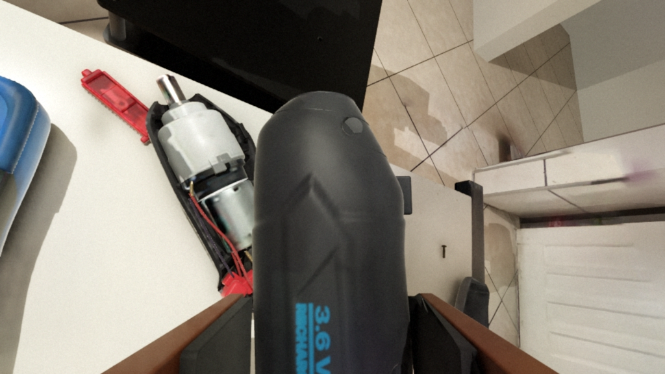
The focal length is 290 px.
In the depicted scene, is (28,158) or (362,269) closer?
(362,269)

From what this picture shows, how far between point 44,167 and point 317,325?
0.506 feet

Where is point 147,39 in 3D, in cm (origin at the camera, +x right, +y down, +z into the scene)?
(-32.6, -25.9, 50.6)

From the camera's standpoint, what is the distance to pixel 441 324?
6.3 cm

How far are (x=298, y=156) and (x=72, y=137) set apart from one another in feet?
0.46

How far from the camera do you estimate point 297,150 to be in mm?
74

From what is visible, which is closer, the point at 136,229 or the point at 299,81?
the point at 136,229

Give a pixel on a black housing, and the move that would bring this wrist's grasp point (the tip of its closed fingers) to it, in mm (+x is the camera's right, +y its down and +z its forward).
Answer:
(340,294), offset (2, -20, -17)

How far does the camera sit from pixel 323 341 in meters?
0.07

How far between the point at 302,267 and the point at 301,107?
0.140ft

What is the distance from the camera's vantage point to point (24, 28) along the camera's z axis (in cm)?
14.0

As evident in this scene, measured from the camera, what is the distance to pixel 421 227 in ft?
0.89

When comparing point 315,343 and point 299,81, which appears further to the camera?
point 299,81

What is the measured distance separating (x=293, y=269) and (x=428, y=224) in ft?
0.76

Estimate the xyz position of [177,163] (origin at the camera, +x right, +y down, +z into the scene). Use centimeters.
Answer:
(-7.6, -1.2, 14.1)

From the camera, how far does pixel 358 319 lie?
0.07m

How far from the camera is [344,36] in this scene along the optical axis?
2.120 ft

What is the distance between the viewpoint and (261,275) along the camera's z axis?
0.07 m
